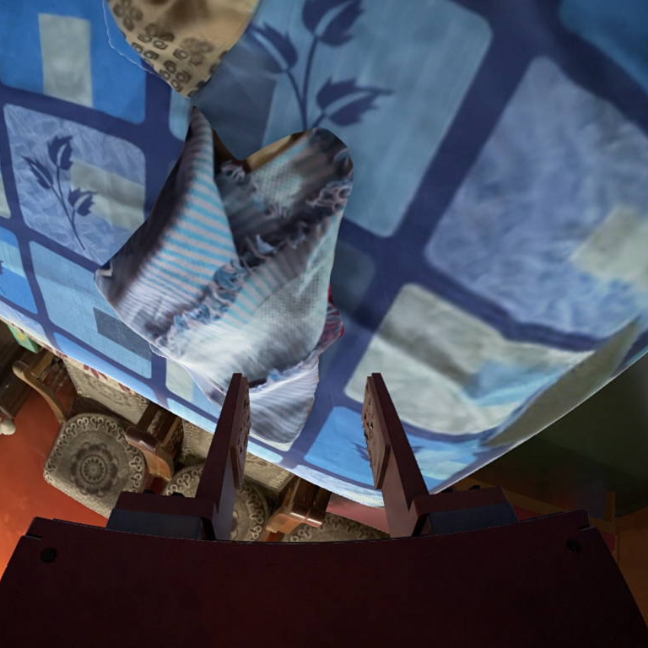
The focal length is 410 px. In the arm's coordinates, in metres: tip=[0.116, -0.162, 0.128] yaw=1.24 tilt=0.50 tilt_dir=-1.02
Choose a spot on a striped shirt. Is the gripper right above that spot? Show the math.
Striped shirt: pixel (234, 236)
Where the gripper would land: (386, 174)
Error right in the picture ~ -0.104 m
Error up in the picture ~ -0.051 m
Picture right, in the arm's axes = (cos(yaw), sin(yaw)) = (cos(1.24), sin(1.24)) = (0.325, 0.946)
Picture up, in the arm's axes = (-sin(yaw), cos(yaw)) = (-0.946, 0.325)
Move = error right * picture right + error up * picture up = -0.104 * (0.325, 0.946) + (-0.051) * (-0.946, 0.325) = (0.014, -0.115) m
New position = tip + move = (0.116, -0.162) + (0.014, -0.115) = (0.130, -0.277) m
Distance to move = sqrt(0.014**2 + (-0.115)**2) = 0.116 m
Lined up (within 0.02 m)? 0.116 >= 0.02, so no
